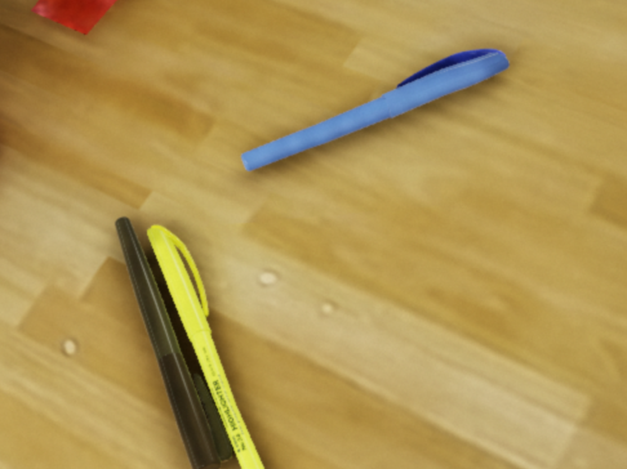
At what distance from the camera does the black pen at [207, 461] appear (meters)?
0.454 metres
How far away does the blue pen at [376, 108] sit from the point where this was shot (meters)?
0.536 metres
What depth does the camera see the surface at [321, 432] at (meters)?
0.469 metres
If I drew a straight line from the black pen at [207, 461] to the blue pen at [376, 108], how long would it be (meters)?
0.190 metres
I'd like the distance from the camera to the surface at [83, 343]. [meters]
0.505 metres
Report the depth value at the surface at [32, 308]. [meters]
0.517 metres
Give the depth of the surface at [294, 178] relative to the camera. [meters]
0.535 metres
